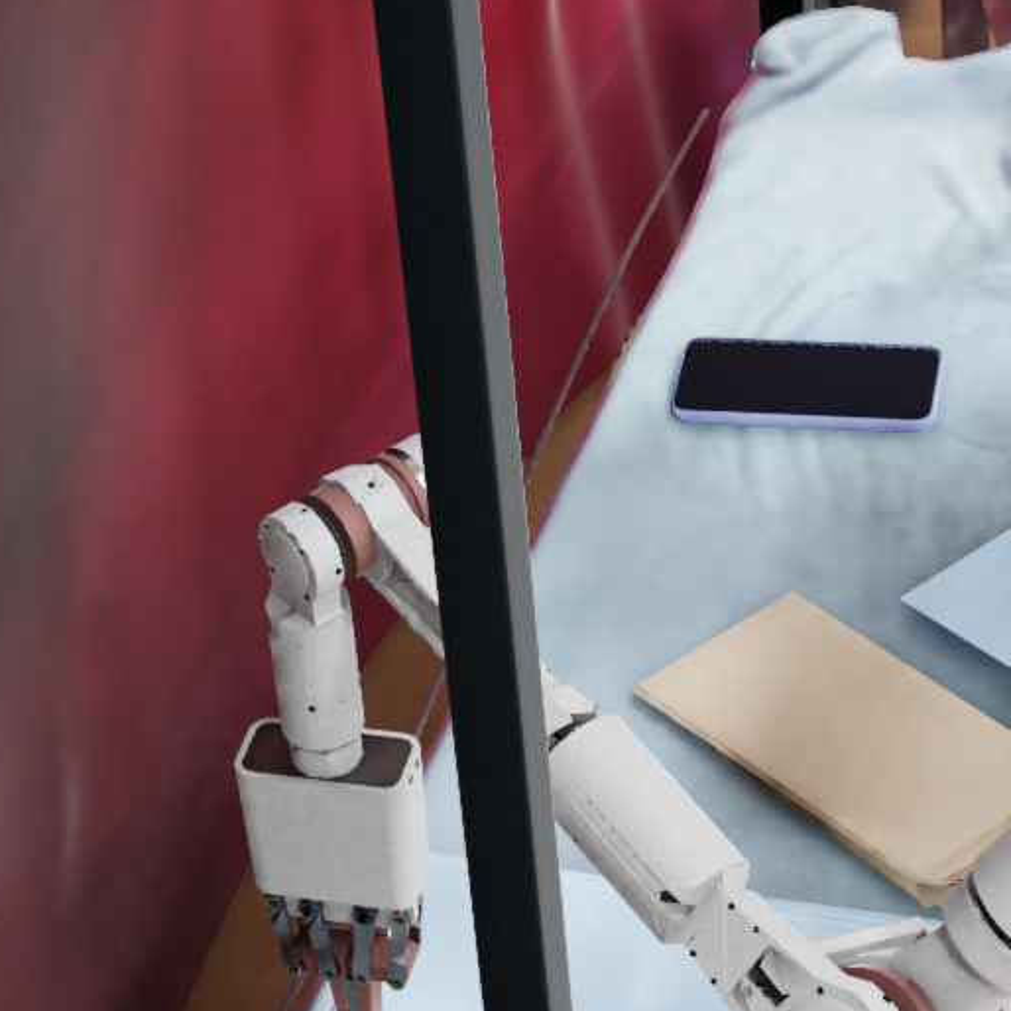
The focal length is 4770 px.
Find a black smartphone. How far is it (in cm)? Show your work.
Location: (768, 398)
Edge pixels: (677, 378), (937, 389)
Size in pixels = sqrt((937 - 677)**2 + (389 - 378)**2) = 260 px
Actual size ~ 16.1 cm
Depth = focal length * actual size / size in pixels = 4770 * 16.1 / 260 = 295.4 cm
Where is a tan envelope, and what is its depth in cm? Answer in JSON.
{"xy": [903, 742], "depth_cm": 267.2}
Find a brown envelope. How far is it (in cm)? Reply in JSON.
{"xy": [921, 893], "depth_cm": 259.4}
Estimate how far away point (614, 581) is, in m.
2.835
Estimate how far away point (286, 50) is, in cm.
320.8
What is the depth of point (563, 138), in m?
3.573
